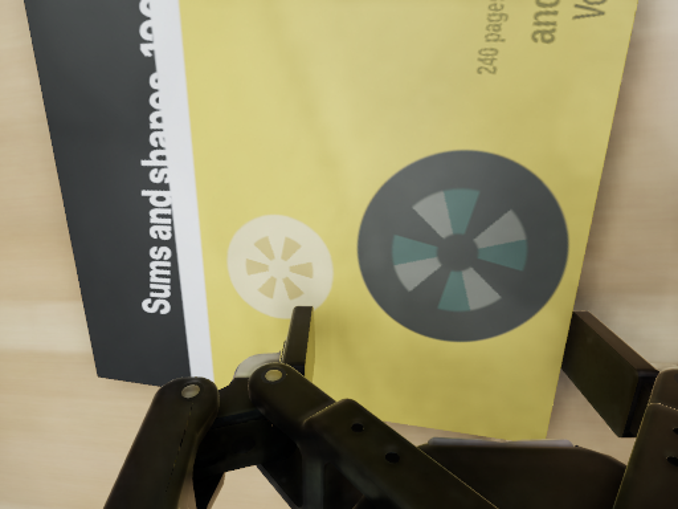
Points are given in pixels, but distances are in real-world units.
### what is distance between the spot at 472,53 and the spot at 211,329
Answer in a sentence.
It's about 13.4 cm.

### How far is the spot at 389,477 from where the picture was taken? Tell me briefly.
Maybe 7.2 cm.

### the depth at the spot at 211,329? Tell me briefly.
Depth: 17.5 cm.

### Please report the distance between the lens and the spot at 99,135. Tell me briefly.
Somewhere near 15.8 cm.

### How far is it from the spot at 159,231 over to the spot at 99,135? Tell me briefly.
Approximately 3.9 cm.

